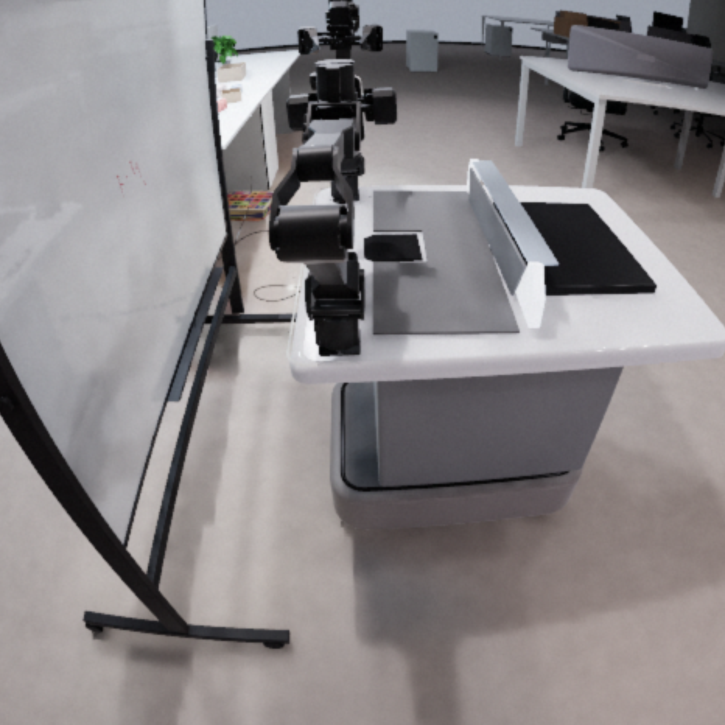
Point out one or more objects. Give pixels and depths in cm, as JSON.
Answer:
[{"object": "whiteboard", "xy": [80, 237], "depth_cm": 72.3}, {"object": "grey mat", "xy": [444, 291], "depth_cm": 91.7}]

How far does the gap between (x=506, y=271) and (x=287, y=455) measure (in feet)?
3.124

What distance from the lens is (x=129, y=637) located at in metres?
1.122

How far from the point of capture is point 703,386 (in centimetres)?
169.0

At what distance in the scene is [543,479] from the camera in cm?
126.1

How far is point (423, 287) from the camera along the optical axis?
36.57 inches

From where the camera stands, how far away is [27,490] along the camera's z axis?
145.5cm

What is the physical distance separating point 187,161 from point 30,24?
767 millimetres

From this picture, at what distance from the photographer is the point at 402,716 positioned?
0.983 m

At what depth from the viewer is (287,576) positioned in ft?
4.177

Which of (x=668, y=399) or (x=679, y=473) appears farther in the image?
(x=668, y=399)

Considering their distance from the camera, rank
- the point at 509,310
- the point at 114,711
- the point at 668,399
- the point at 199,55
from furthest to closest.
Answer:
the point at 668,399
the point at 199,55
the point at 114,711
the point at 509,310

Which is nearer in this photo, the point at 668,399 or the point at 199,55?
the point at 199,55

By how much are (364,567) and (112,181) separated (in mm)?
1078

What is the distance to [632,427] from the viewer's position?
62.27 inches

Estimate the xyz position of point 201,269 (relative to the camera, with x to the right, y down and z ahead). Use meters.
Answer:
(-0.469, -0.262, 1.433)

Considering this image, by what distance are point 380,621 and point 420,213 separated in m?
0.990

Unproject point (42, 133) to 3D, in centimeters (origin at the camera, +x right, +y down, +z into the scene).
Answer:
(-45.2, -30.6, 57.4)
